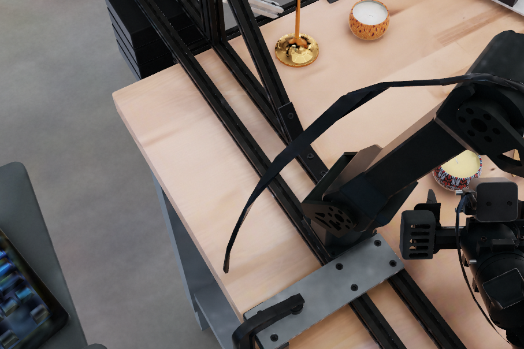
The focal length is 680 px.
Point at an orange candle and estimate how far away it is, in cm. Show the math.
Location: (376, 18)
Edges: (348, 19), (389, 19)
Apparent size = 389 − 348 = 41 px
Actual size ≈ 6.2 cm
Depth = focal length × actual size ÷ apparent size = 680 × 6.2 ÷ 41 = 102.8 cm
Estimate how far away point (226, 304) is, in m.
1.389
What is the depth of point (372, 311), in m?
0.754
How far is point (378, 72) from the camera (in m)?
0.996
